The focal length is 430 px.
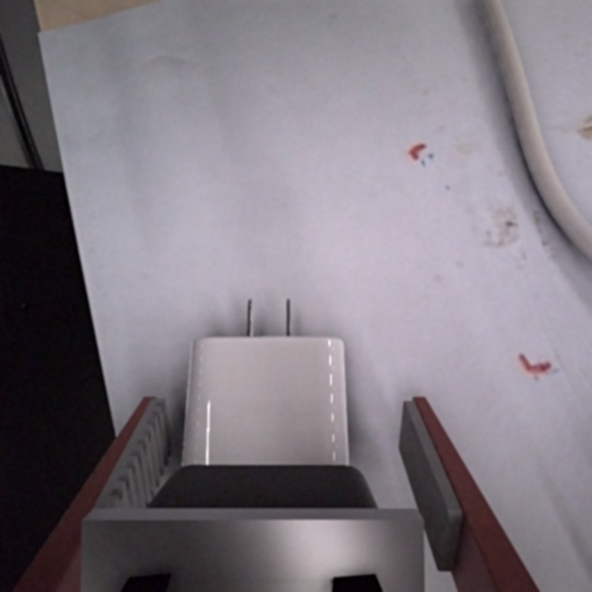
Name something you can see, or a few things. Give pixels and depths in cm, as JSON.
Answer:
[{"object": "white power strip cord", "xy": [502, 34], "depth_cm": 19.1}]

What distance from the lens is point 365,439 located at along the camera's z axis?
0.475 feet

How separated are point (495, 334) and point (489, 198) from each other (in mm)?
57

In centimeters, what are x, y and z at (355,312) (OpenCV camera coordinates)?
(2.2, 0.6, 16.0)

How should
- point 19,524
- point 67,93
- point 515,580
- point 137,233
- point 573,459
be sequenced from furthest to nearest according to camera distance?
point 19,524
point 67,93
point 137,233
point 573,459
point 515,580

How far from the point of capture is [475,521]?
87mm

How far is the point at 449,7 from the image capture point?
212 mm

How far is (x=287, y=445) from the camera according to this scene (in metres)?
0.12

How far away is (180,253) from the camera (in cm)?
16.8

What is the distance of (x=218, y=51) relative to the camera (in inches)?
7.99

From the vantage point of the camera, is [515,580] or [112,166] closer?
[515,580]

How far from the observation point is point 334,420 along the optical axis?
0.12 meters

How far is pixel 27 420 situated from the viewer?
45.4cm

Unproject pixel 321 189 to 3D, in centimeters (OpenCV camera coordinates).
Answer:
(1.0, -4.4, 17.7)

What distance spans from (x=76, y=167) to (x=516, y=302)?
18.5 centimetres

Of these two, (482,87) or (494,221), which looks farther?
(482,87)

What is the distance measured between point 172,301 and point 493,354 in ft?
0.39

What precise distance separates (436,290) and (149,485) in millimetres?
116
